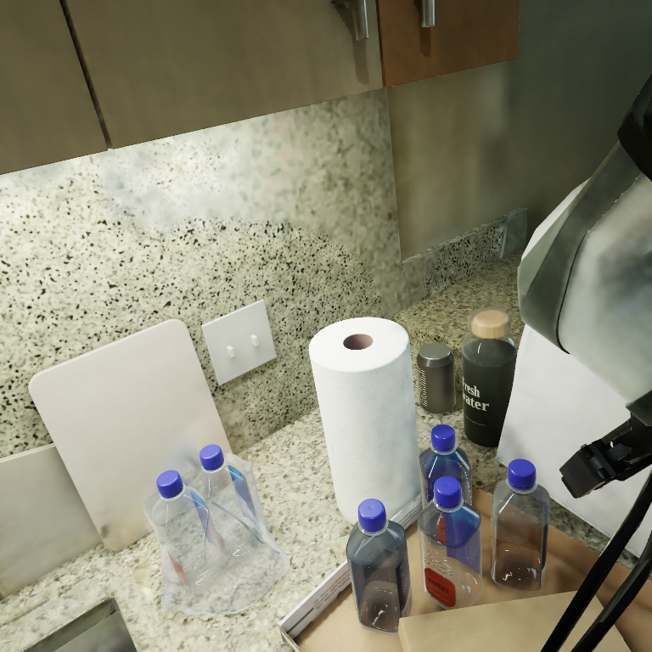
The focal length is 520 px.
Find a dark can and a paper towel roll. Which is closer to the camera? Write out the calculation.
Dark can: at (435, 376), depth ≈ 91.7 cm
Paper towel roll: at (368, 387), depth ≈ 63.6 cm
Compare the depths: 63.6 < 91.7
Closer to the camera: paper towel roll
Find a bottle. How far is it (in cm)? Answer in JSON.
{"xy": [514, 544], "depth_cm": 60.1}
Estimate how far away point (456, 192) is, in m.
1.119
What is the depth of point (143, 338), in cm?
76.1
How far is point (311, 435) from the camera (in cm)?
96.4
